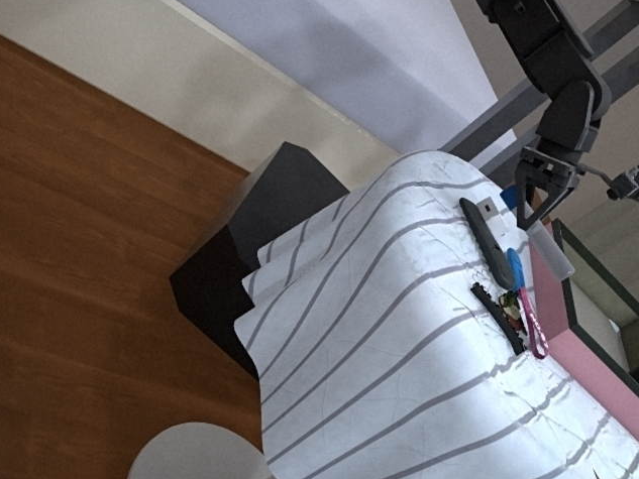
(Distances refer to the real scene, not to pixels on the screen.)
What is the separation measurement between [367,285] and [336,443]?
0.615ft

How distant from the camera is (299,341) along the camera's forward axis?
99.0cm

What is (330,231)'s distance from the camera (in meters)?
1.045

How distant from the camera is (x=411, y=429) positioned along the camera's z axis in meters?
0.862

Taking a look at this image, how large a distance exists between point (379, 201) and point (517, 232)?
336 millimetres

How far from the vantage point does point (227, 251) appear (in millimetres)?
1596

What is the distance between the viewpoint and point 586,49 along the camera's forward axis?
937mm

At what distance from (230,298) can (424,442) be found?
830mm

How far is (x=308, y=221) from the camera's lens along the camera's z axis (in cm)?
114.4

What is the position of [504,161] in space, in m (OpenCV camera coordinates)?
(0.393, -0.165, 1.633)

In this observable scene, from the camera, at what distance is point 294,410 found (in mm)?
944

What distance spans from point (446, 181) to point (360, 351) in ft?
1.139

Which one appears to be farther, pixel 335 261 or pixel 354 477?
pixel 335 261

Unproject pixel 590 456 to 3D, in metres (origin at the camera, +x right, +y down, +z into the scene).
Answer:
(0.322, 0.258, 0.916)

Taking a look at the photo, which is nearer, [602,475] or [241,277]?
[602,475]

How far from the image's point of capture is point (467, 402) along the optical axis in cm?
83.0
